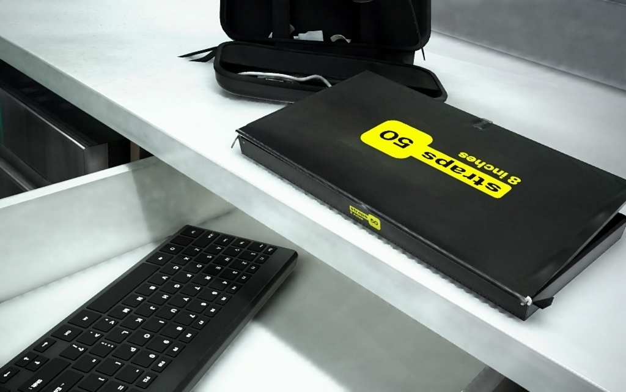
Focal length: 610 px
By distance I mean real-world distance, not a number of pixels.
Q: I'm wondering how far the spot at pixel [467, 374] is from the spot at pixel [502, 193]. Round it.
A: ~19 centimetres
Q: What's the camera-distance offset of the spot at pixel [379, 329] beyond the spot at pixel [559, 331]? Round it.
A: ~22 centimetres
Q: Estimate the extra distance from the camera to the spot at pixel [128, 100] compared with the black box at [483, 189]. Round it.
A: ~14 centimetres
